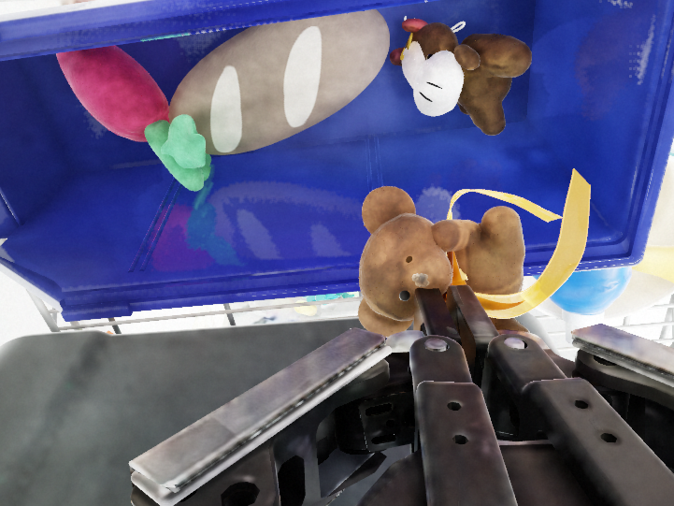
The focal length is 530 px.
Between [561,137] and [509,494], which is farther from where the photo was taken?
[561,137]

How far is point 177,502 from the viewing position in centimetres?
7.8

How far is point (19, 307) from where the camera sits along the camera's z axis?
4.011ft

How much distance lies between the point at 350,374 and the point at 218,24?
137 mm

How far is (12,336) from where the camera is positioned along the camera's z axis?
1.191 metres

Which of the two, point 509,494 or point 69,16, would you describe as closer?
point 509,494

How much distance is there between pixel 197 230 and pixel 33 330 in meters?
1.182

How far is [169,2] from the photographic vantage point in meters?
0.178

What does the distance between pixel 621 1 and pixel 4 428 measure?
424 millimetres

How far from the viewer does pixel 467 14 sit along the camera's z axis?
0.978 ft

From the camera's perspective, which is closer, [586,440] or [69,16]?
[586,440]

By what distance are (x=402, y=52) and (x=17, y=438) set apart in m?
0.342

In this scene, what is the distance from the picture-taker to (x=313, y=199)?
29.6 centimetres

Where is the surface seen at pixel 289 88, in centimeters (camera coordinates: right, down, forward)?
(-2.5, -8.5, 27.2)

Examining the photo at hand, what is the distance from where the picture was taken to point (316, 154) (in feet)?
1.102

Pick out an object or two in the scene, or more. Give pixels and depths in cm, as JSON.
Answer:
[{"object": "magenta beet plush", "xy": [117, 101], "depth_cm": 27.7}, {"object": "small teddy bear", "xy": [412, 261], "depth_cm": 16.6}, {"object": "brown doll", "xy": [455, 74], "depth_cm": 26.8}]

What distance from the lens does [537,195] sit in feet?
0.889

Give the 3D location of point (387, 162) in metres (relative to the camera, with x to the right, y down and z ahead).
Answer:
(0.030, -0.054, 0.317)
